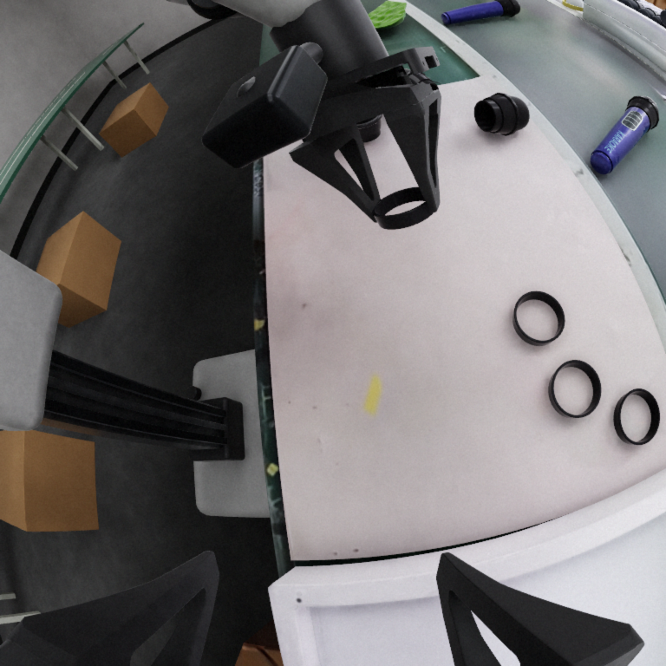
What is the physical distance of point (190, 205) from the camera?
1.604 m

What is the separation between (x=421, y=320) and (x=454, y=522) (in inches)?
6.23

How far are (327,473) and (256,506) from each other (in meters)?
0.655

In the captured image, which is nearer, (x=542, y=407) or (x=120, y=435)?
(x=542, y=407)

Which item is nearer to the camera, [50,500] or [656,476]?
[656,476]

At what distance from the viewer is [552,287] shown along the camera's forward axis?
0.798 ft

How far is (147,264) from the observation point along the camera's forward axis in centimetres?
153.6

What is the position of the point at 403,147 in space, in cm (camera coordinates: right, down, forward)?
(3.8, -9.9, 16.1)

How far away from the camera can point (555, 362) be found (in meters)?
0.224

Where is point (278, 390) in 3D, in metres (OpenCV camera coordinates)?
(-0.046, 0.048, 0.281)

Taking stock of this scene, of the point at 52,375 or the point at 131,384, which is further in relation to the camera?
the point at 131,384

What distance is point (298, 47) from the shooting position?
0.321 ft

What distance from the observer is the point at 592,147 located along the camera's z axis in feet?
0.947

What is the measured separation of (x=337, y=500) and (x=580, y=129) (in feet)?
1.661

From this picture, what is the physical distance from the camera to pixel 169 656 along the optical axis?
6.2cm

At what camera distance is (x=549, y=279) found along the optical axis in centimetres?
24.6

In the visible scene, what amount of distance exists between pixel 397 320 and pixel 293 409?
112 millimetres

